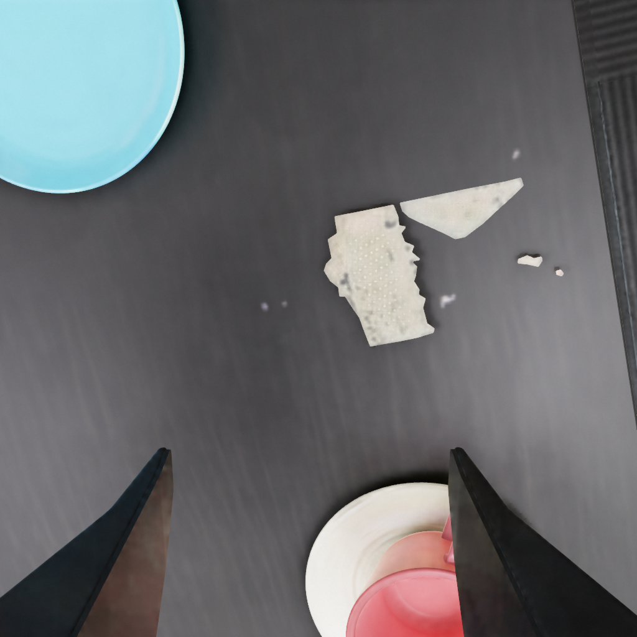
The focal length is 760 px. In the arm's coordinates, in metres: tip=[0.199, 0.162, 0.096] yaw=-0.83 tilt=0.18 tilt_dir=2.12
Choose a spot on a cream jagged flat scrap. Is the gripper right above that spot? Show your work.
Cream jagged flat scrap: pixel (374, 261)
Where the gripper would land: (359, 345)
Error right in the image ~ 0.006 m
Error up in the image ~ 0.033 m
Image right, in the arm's axes = (cos(yaw), sin(yaw)) = (cos(-0.83), sin(-0.83)) = (0.675, -0.738)
Image up, in the arm's axes = (-sin(yaw), cos(yaw)) = (0.738, 0.675)
Move = error right * image right + error up * image up = 0.006 * (0.675, -0.738) + 0.033 * (0.738, 0.675) = (0.028, 0.018) m
Goal = tip + move = (0.199, 0.162) + (0.028, 0.018) = (0.227, 0.180) m
Distance to move = sqrt(0.028**2 + 0.018**2) = 0.033 m
Lined up (within 0.02 m)? 0.033 >= 0.02, so no
